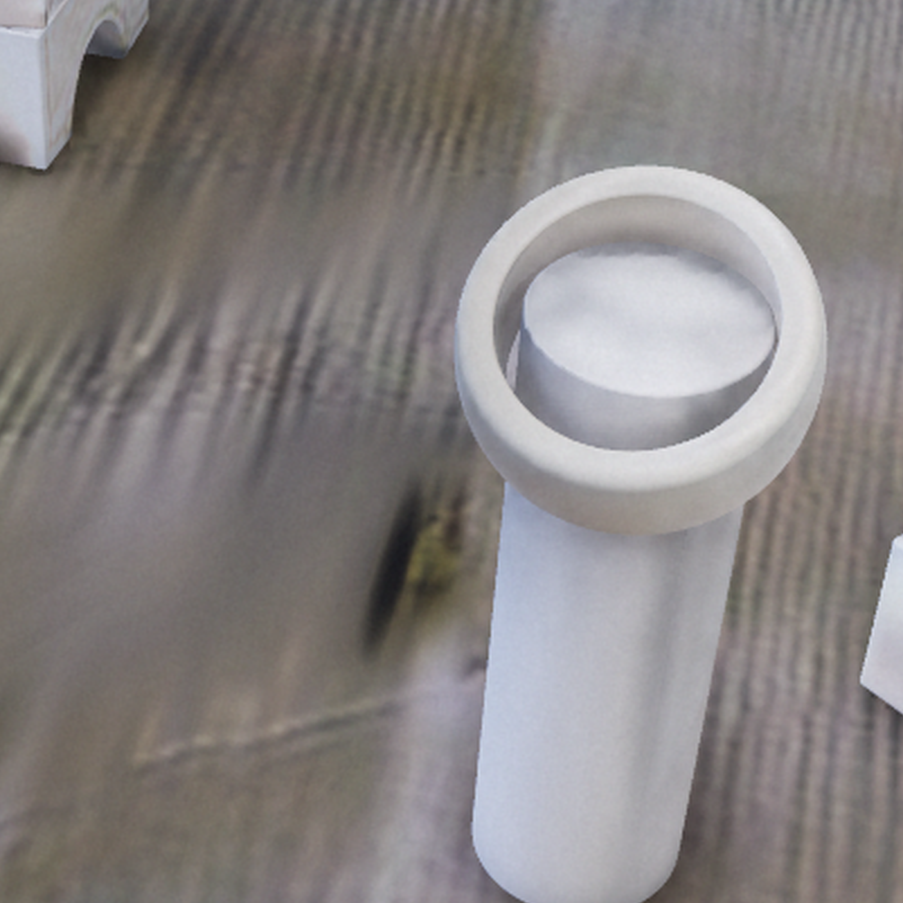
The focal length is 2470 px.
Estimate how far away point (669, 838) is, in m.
0.335
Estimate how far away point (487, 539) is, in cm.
39.6
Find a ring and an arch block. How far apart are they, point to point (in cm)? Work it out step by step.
Ring: at (620, 210), depth ≈ 28.7 cm
Arch block: at (14, 82), depth ≈ 45.7 cm
Gap across the image ≈ 10.4 cm
Depth gap = 45.7 - 28.7 = 17.0 cm
Distance = sqrt(gap across the image^2 + depth gap^2) = sqrt(10.4^2 + 17.0^2) = 19.9 cm
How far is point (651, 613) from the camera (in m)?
0.298
